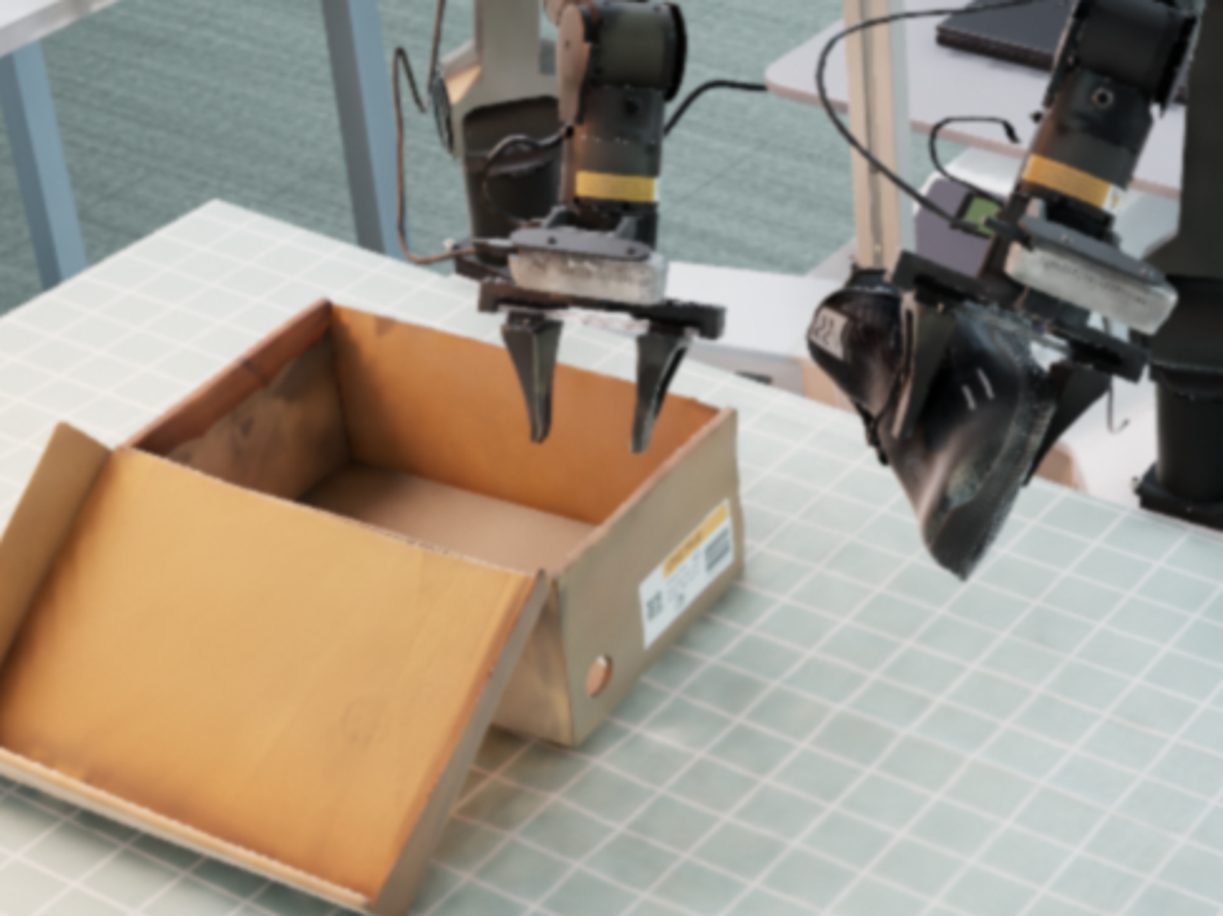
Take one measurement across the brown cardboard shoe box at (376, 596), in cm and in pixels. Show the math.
True size ≈ 38.1 cm
Endpoints: (35, 468), (628, 691)
Size in pixels = √((628 - 35)² + (691 - 468)²) = 634 px
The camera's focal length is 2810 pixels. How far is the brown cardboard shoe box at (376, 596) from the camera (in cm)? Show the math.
Distance from the camera = focal length × true size / size in pixels = 2810 × 38.1 / 634 = 168.9 cm
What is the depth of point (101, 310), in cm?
211.2
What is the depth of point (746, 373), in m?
2.265
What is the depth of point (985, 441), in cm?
143.3
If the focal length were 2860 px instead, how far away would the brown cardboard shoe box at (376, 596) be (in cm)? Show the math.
Distance from the camera = focal length × true size / size in pixels = 2860 × 38.1 / 634 = 171.9 cm
